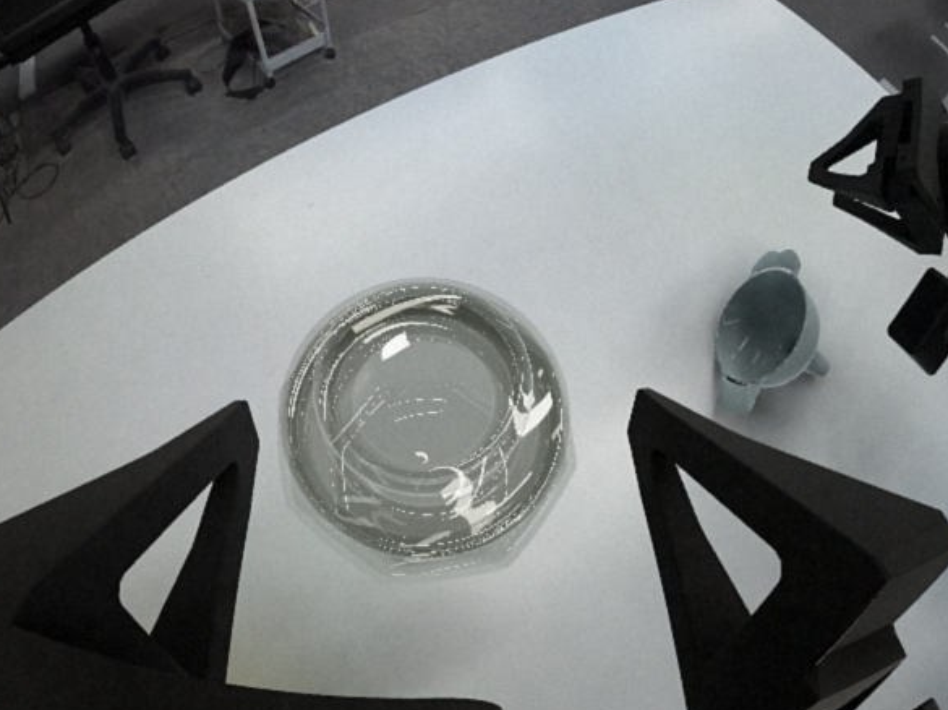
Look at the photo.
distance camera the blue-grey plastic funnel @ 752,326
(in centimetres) 33.3 cm
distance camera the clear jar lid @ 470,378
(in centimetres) 13.9 cm
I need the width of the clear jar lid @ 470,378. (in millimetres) 94 mm
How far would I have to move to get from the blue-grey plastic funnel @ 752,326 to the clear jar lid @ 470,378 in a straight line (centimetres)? 28.9 cm
